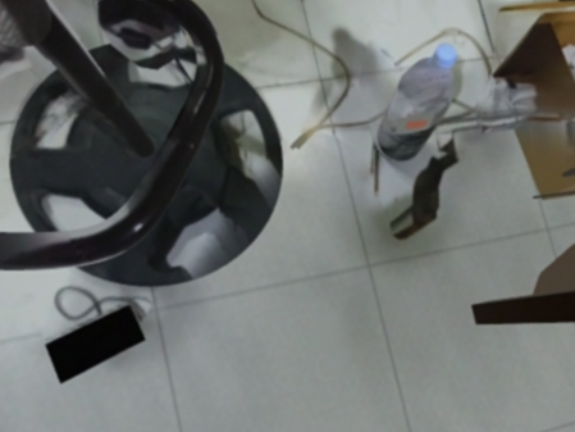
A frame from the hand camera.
camera range to the clear water bottle at column 429, row 91 (mm) = 650
true distance the crumpled whitish wrapper at column 503, row 103 to the thin beige cord at column 323, row 121 (mm) = 370
the point at column 147, row 254–the black rectangular box at column 81, row 354 distance (mm) = 196
the point at column 27, row 210 depth (from camera) (mm) = 832
measured distance the point at column 391, row 136 to the clear water bottle at column 429, row 91 (mm) = 153
measured depth of the crumpled whitish wrapper at column 503, row 103 (mm) = 870
the point at column 509, row 114 → the point at column 27, row 210 length (mm) = 905
